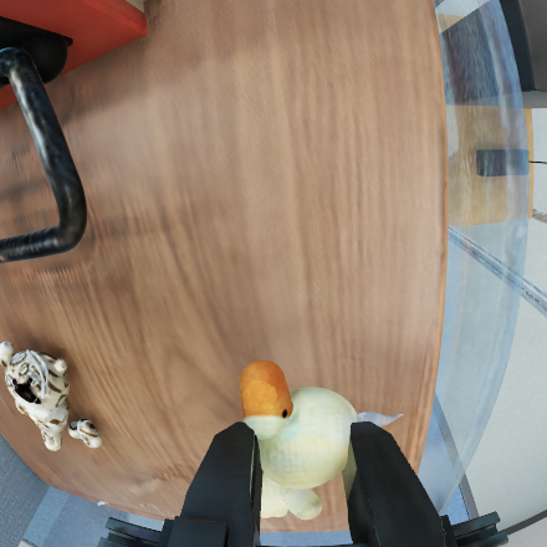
How far forward of the tool tip is the spotted plush toy @ (31, 386), along the tool axis, in cm? Tell me briefly. Approx. 1.7 centimeters.
does the gripper need to shift left to line up with the spotted plush toy @ (31, 386) Yep.
